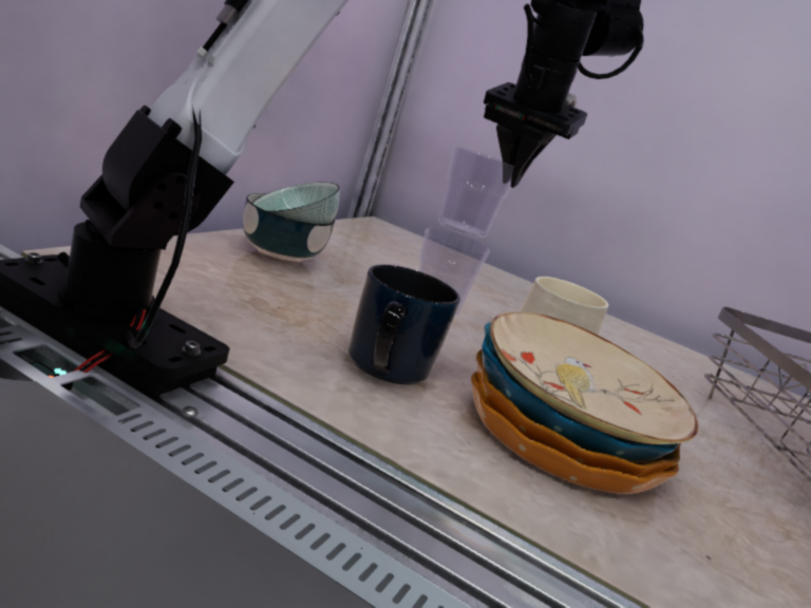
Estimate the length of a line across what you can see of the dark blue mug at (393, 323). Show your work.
Physical size ≈ 8.5 cm
Edges: (357, 311), (444, 340)
Apparent size = √((444 - 357)² + (340 - 311)²) = 92 px
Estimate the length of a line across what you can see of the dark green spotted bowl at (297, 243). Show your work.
Physical size ≈ 10.6 cm
Edges: (243, 216), (325, 247)
Apparent size = √((325 - 243)² + (247 - 216)²) = 88 px
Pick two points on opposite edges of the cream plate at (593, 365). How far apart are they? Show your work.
Physical size ≈ 19.3 cm
Edges: (490, 329), (696, 432)
Apparent size = √((696 - 490)² + (432 - 329)²) = 230 px
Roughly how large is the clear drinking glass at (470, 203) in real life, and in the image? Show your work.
Physical size ≈ 9.4 cm
Edges: (462, 233), (485, 155)
Apparent size = √((485 - 462)² + (233 - 155)²) = 81 px
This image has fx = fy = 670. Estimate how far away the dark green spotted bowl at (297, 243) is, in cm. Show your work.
Depth = focal length · physical size / apparent size = 670 · 10.6 / 88 = 80.7 cm
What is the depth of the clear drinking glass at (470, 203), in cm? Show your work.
Depth = focal length · physical size / apparent size = 670 · 9.4 / 81 = 77.8 cm
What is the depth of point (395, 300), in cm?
57.9
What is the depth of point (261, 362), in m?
0.57
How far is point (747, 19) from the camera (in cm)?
98.2
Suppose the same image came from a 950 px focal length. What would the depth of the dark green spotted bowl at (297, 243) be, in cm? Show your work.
Depth = focal length · physical size / apparent size = 950 · 10.6 / 88 = 114.4 cm
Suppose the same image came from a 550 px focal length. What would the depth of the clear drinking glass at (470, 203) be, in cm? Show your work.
Depth = focal length · physical size / apparent size = 550 · 9.4 / 81 = 63.8 cm
